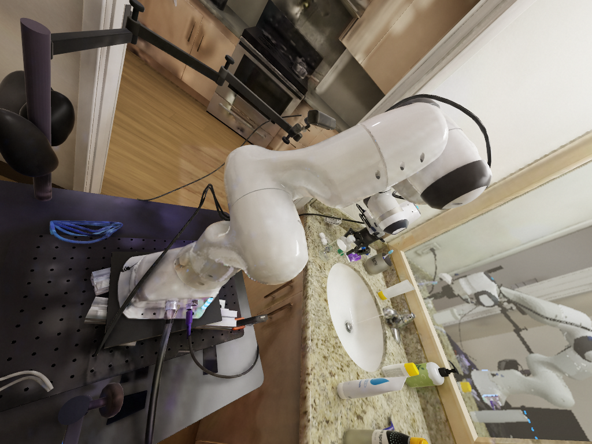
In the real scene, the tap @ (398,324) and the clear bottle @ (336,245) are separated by 457 mm, point to point.
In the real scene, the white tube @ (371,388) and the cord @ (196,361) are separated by 415 mm, point to point.
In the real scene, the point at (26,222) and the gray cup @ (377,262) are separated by 1138 mm, point to point.
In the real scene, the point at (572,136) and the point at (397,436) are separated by 1174 mm, point to point.
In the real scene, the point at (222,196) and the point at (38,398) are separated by 1621 mm, point to point.
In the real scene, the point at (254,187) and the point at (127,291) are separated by 375 mm, point to point.
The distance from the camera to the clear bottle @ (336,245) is 815 mm.
